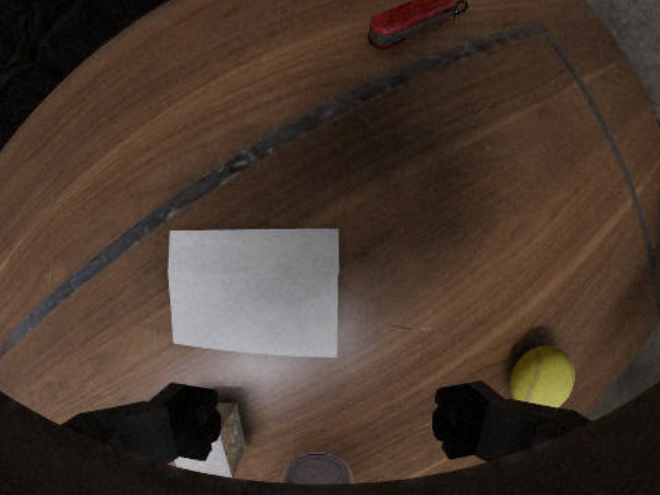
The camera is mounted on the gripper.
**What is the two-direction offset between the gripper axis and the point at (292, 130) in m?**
left 0.028 m, up 0.153 m

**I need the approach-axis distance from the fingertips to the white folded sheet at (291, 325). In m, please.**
0.163 m

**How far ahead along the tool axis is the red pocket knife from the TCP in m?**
0.136 m

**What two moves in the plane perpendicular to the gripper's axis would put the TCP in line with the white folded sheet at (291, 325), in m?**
left 0.028 m, down 0.014 m

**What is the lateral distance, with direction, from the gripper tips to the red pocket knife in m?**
right 0.069 m

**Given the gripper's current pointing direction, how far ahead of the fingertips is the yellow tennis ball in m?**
0.105 m

